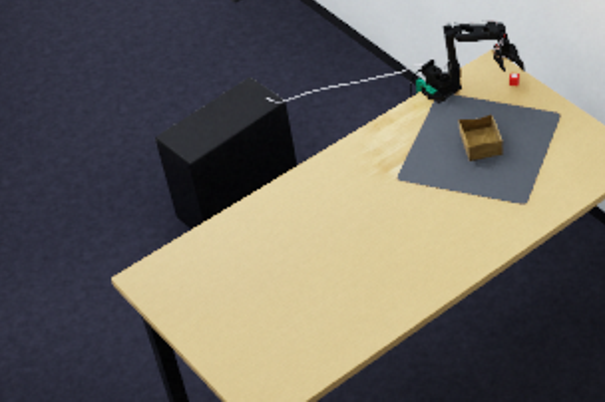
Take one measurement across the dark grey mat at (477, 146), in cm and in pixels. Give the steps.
Physical size ≈ 38.6 cm
Opposite edges: (417, 135), (543, 159)
Size in the image = sqrt((543 - 417)^2 + (159 - 135)^2) = 128 px
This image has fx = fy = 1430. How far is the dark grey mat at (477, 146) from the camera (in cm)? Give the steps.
Distance from the camera = focal length * physical size / size in the image = 1430 * 38.6 / 128 = 431.2 cm
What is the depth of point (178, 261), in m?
3.952
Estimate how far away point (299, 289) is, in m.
3.855
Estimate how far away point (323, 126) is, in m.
5.419
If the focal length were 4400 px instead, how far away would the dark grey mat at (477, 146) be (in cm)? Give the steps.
Distance from the camera = focal length * physical size / size in the image = 4400 * 38.6 / 128 = 1326.9 cm
